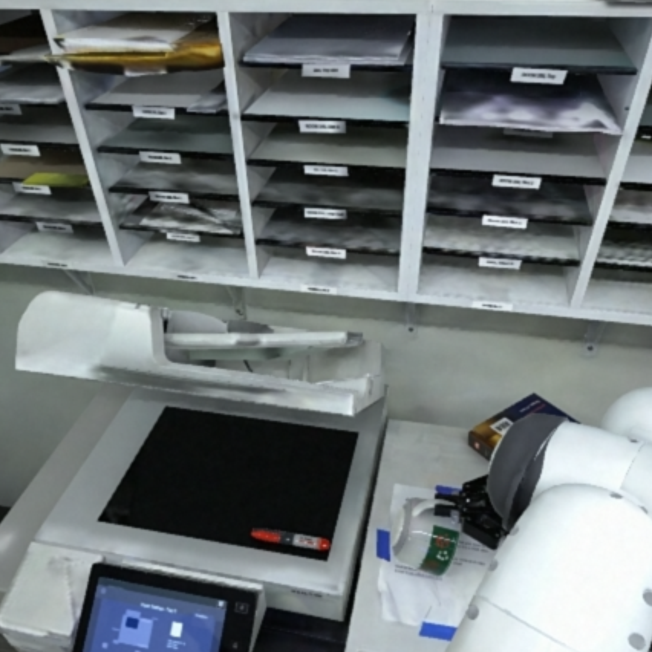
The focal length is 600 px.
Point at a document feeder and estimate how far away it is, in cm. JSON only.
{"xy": [146, 332], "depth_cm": 90.6}
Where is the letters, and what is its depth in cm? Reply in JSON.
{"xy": [135, 35], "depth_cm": 78.8}
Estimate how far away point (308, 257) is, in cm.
104.8
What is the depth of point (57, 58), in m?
0.814
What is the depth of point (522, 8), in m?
0.680
